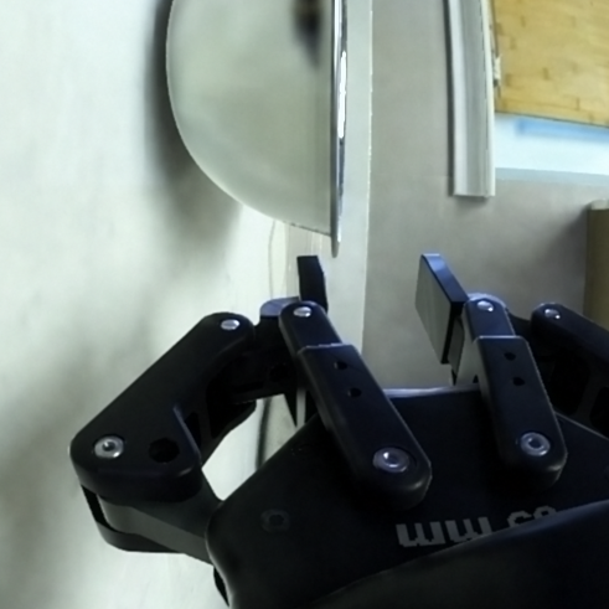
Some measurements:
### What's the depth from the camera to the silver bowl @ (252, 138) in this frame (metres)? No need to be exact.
0.17 m

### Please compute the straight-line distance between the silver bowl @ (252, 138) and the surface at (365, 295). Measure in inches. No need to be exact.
22 in

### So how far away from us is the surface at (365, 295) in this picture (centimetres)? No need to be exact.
71 cm

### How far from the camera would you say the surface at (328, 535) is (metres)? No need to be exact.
0.07 m

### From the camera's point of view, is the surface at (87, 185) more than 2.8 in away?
yes

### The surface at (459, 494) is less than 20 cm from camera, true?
yes

